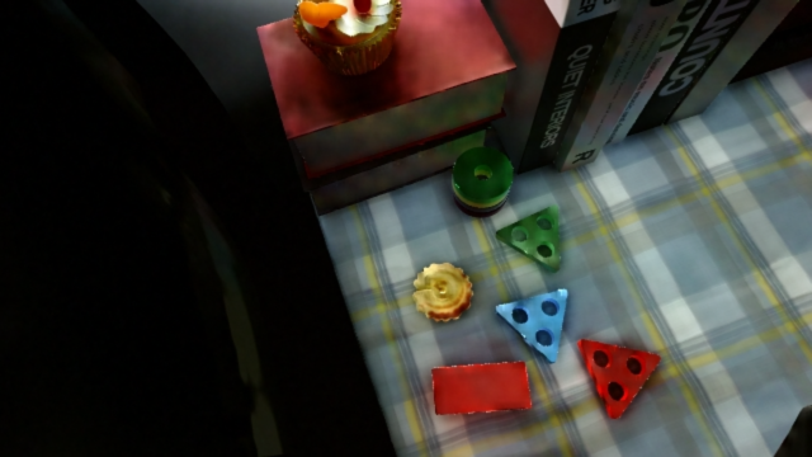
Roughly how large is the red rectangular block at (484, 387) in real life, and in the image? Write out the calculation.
True span: about 6.0 cm
Edge pixels: (434, 391), (528, 384)
Span in pixels = sqrt((528 - 434)^2 + (391 - 384)^2) = 94 px
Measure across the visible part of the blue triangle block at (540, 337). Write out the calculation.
True span: about 4.3 cm
Edge pixels: (530, 298), (546, 360)
Span in pixels = sqrt((546 - 530)^2 + (360 - 298)^2) = 64 px
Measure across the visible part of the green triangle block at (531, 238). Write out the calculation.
True span: about 4.5 cm
Edge pixels: (497, 238), (559, 238)
Span in pixels = 559 - 497 = 62 px
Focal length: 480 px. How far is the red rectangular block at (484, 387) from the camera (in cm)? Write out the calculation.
Depth = focal length * true span / span in pixels = 480 * 6.0 / 94 = 30.6 cm
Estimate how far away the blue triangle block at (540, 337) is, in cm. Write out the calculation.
Depth = focal length * true span / span in pixels = 480 * 4.3 / 64 = 32.2 cm
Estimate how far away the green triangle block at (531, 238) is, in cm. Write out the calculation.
Depth = focal length * true span / span in pixels = 480 * 4.5 / 62 = 34.8 cm
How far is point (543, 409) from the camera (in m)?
0.318
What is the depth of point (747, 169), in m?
0.374
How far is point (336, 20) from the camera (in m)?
0.274
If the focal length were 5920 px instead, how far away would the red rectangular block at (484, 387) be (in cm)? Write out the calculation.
Depth = focal length * true span / span in pixels = 5920 * 6.0 / 94 = 377.9 cm
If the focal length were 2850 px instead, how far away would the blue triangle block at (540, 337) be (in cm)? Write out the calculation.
Depth = focal length * true span / span in pixels = 2850 * 4.3 / 64 = 191.5 cm
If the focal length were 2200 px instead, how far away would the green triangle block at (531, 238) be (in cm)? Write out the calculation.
Depth = focal length * true span / span in pixels = 2200 * 4.5 / 62 = 159.7 cm
